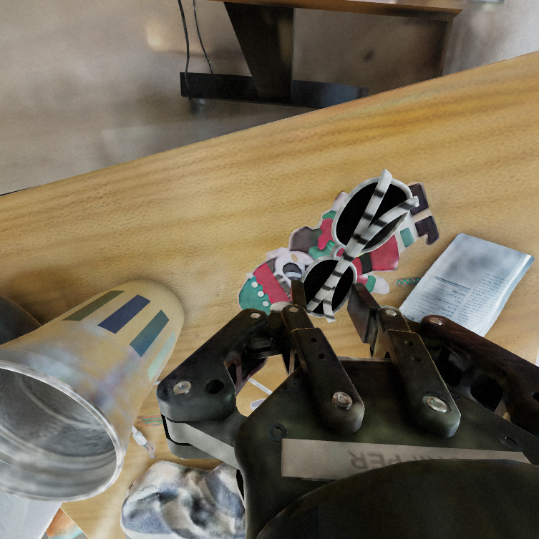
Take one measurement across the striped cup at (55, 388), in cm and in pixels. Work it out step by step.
Real size: about 9.0 cm
Endpoints: (31, 331), (101, 493)
Apparent size = sqrt((101 - 31)^2 + (493 - 331)^2) = 176 px
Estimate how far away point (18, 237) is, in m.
0.210
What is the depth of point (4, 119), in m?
1.008
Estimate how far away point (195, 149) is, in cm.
17.7
